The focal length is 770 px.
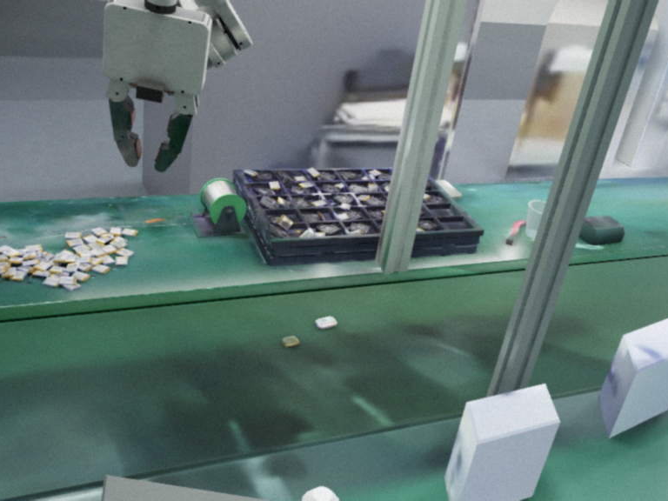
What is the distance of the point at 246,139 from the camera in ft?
8.371

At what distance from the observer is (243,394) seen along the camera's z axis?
3.586 feet

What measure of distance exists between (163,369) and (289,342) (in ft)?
0.646

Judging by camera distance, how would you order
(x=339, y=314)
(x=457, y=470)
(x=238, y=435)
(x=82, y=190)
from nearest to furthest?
(x=457, y=470) → (x=238, y=435) → (x=339, y=314) → (x=82, y=190)

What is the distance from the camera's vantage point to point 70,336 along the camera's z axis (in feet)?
3.786

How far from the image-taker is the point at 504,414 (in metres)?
0.920

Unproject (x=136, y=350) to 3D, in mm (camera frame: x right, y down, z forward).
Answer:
(-290, 147, 1146)

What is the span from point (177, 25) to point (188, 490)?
27.04 inches

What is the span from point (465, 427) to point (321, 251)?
1.856 feet

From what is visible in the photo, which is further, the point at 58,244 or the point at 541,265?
the point at 58,244

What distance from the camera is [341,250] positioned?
1432 millimetres

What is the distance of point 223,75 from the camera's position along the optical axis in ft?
7.870

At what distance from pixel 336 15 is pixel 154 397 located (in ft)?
5.632

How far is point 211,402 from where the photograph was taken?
42.16 inches

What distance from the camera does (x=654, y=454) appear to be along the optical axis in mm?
1091

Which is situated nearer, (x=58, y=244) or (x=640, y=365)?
(x=640, y=365)

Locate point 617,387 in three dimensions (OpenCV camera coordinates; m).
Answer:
(0.418, 0.202, 1.109)
